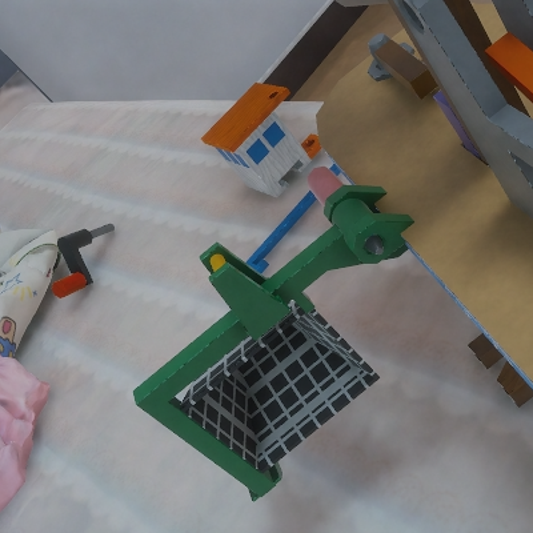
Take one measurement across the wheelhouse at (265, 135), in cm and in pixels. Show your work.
Actual size ≈ 8.2 cm
Edges: (234, 104), (301, 171)
Size in the image = √((301 − 234)² + (171 − 104)²) = 95 px
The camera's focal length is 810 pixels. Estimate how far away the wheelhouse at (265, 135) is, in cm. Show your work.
Depth = focal length × actual size ÷ size in the image = 810 × 8.2 ÷ 95 = 69.9 cm
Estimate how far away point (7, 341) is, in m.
0.735
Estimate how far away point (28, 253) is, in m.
0.807
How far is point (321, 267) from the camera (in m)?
0.346
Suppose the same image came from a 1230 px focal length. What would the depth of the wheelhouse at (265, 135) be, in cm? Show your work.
Depth = focal length × actual size ÷ size in the image = 1230 × 8.2 ÷ 95 = 106.2 cm
